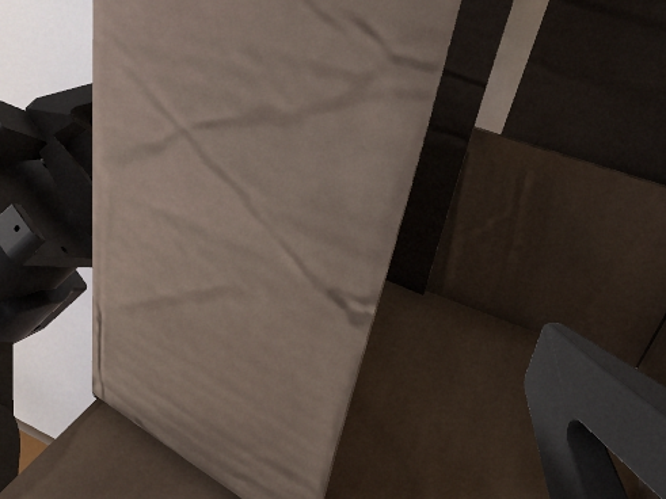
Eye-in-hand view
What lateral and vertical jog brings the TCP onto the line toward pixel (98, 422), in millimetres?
Move the gripper 63 millimetres left and 148 millimetres down.
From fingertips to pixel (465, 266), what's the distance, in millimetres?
Close to 280 millimetres.
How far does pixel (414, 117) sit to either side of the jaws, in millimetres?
46 millimetres right, roughly.
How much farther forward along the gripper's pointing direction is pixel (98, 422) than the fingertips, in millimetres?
Approx. 107 millimetres.
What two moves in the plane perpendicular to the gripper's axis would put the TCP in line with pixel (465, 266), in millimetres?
The alignment correction needed for pixel (465, 266) in the end effector's frame is 115 millimetres right and 150 millimetres down.
